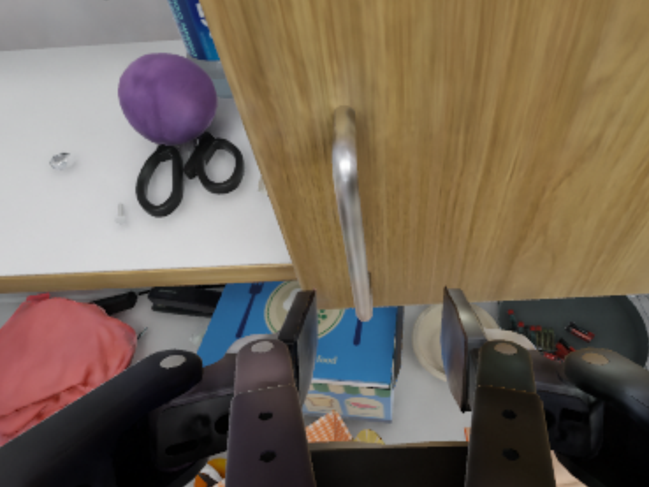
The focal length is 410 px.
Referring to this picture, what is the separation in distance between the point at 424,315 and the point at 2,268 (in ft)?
1.993

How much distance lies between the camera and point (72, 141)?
376 millimetres

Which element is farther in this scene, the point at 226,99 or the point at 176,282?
the point at 226,99

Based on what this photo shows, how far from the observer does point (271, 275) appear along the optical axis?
0.269 m

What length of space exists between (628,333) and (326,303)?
71.5cm

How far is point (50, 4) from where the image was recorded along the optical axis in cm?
46.0

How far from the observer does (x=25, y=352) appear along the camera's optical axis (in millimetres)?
806

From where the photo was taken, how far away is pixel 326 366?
57.1cm

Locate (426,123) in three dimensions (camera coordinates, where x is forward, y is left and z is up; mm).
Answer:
(145, -38, 44)

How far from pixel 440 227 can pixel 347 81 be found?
3.40 inches

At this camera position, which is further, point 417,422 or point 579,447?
point 417,422

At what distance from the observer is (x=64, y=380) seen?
762 mm

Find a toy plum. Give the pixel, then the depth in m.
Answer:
[164,88], 0.300 m

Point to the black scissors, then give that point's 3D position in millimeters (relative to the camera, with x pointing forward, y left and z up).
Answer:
[211, 145], at (330, 84, 77)

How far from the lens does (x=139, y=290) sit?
3.030ft

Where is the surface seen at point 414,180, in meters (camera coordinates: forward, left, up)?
(0.167, -0.039, 0.027)

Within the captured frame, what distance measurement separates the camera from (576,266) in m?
0.208

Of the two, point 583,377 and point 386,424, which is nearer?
point 583,377

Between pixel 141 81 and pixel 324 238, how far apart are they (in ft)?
0.656
